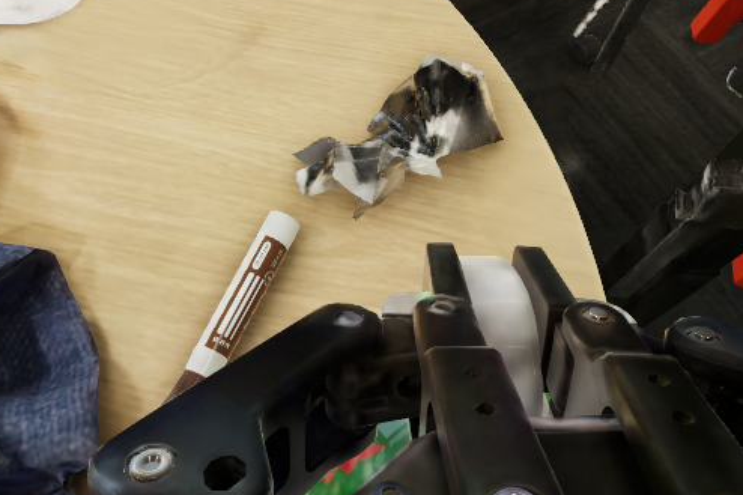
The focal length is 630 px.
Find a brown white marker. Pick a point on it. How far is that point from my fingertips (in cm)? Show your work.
Where the fingertips would meet: at (480, 280), depth: about 17.1 cm
Brown white marker: at (238, 300), depth: about 31.0 cm
Ahead = object depth - fingertip depth = 31.0 - 17.1 = 13.9 cm
Right of the fingertips: about -9.3 cm
Down from the fingertips: about 1.8 cm
Straight-line distance = sqrt(ahead^2 + right^2 + down^2) = sqrt(13.9^2 + (-9.3)^2 + 1.8^2) = 16.8 cm
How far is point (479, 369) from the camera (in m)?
0.096
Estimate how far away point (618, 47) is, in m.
0.546
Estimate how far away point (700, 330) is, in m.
0.119
